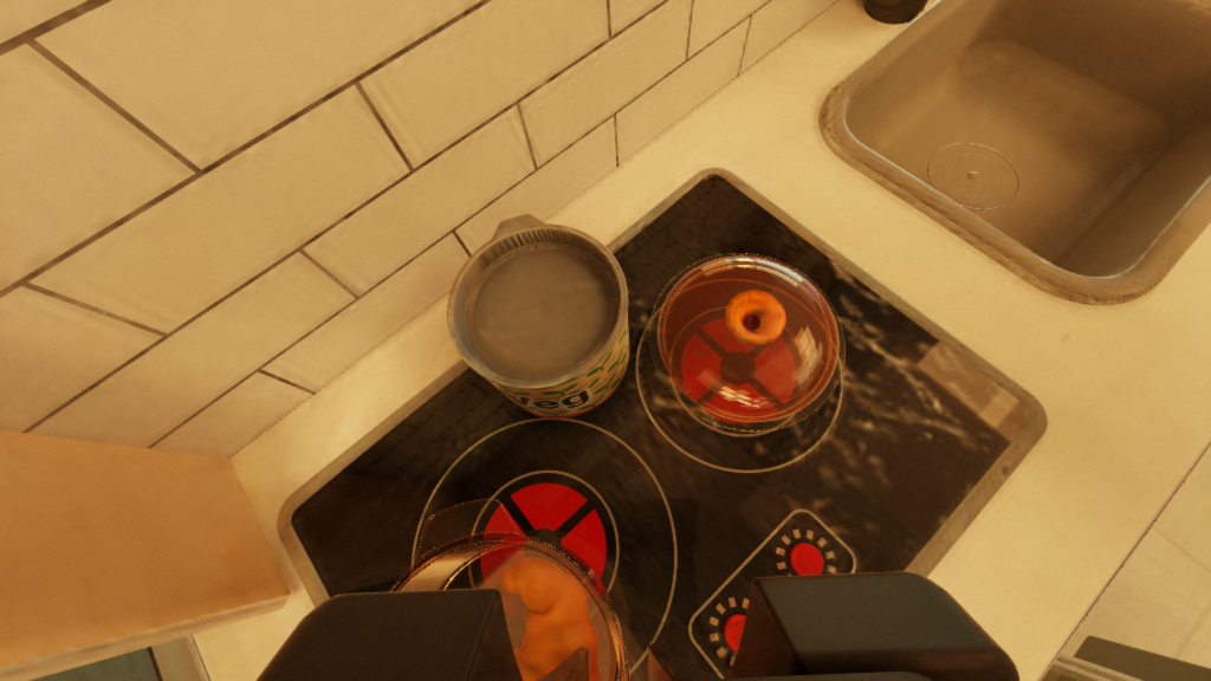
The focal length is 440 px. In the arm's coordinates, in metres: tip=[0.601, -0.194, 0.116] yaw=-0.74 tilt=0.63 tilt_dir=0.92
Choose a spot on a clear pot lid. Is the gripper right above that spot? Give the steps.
Clear pot lid: pixel (730, 347)
Spot straight below the gripper: (621, 634)
Offset right in the picture ≈ 0.053 m
Offset up in the picture ≈ 0.105 m
Picture right, in the arm's axes = (cos(yaw), sin(yaw)) = (cos(-0.74), sin(-0.74)) = (0.738, -0.674)
Picture up, in the arm's axes = (-sin(yaw), cos(yaw)) = (0.674, 0.738)
Move = offset right · picture right + offset up · picture up = 0.053 · (0.738, -0.674) + 0.105 · (0.674, 0.738) = (0.110, 0.042) m
Goal = tip + move = (0.601, -0.194) + (0.110, 0.042) = (0.711, -0.152) m
Distance to move = √(0.110² + 0.042²) = 0.118 m
Lined up (within 0.02 m)? 0.118 ≥ 0.02, so no
